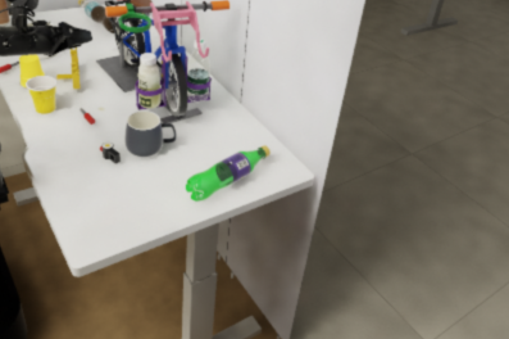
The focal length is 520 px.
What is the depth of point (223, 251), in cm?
195.6
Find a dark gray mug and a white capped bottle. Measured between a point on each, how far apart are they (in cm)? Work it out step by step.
Dark gray mug: at (144, 136), depth ≈ 125.5 cm
White capped bottle: at (150, 66), depth ≈ 133.7 cm
Offset in the image plane ≈ 17.9 cm
Depth offset = 133.7 − 125.5 = 8.2 cm
Distance = √(offset in the image plane² + depth offset²) = √(17.9² + 8.2²) = 19.7 cm
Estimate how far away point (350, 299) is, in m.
1.943
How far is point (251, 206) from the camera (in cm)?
123.0
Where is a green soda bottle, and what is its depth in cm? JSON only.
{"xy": [237, 171], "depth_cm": 123.6}
